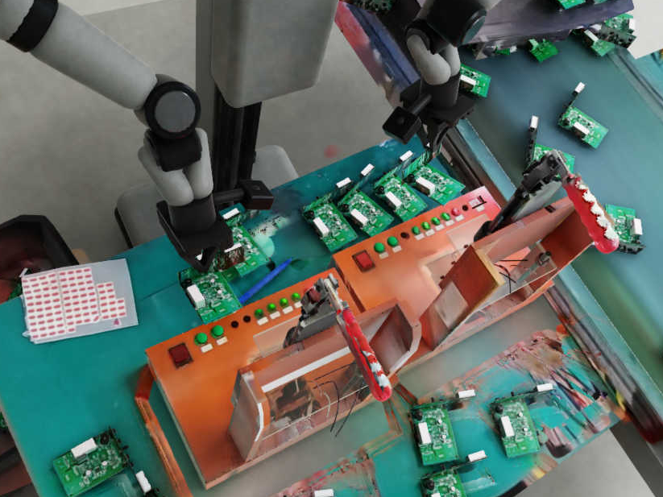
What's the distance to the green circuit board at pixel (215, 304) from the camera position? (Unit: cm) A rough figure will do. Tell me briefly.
About 92 cm from the camera.
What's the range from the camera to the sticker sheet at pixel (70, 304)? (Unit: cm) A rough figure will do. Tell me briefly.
Maybe 100 cm.
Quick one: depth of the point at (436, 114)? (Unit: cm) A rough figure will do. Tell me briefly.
The depth is 102 cm.
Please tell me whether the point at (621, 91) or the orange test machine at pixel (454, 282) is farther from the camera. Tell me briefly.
That's the point at (621, 91).
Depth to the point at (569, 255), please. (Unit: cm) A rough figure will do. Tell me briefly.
Looks like 92 cm.
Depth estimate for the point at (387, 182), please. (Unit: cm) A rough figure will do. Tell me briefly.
118 cm from the camera.
